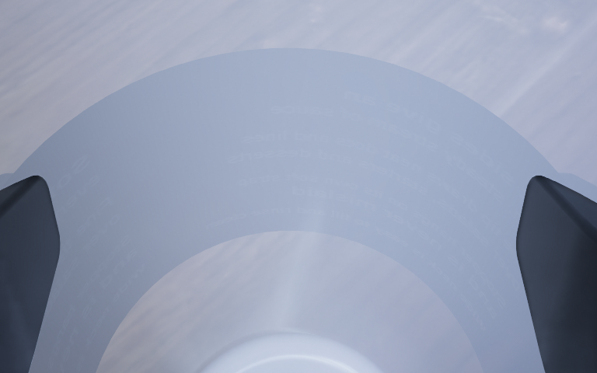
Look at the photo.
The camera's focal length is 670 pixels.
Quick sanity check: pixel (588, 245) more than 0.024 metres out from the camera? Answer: yep
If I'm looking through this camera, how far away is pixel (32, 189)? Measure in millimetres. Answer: approximately 68 millimetres
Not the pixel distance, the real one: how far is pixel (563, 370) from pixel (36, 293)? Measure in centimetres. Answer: approximately 5.3 centimetres
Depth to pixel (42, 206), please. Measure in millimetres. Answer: approximately 70 millimetres
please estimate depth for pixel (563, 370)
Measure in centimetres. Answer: approximately 6.3 centimetres
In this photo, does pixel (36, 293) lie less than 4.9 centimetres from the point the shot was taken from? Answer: nope
